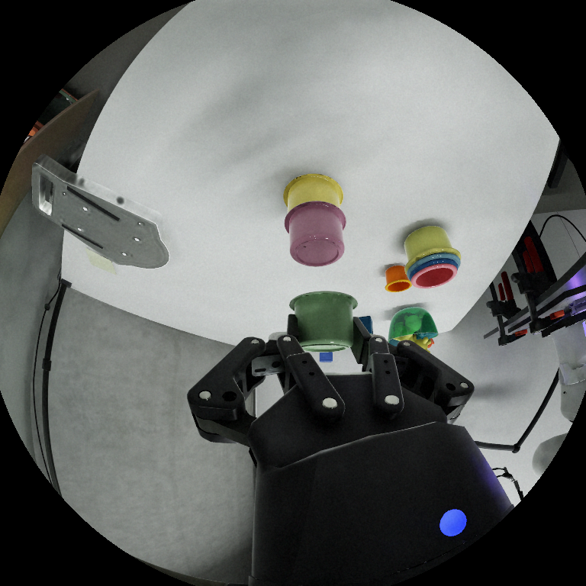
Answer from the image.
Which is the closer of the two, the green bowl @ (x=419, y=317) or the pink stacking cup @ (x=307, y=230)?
The pink stacking cup
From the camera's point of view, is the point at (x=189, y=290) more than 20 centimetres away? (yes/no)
Yes
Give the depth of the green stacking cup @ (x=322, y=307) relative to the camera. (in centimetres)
14.5 centimetres
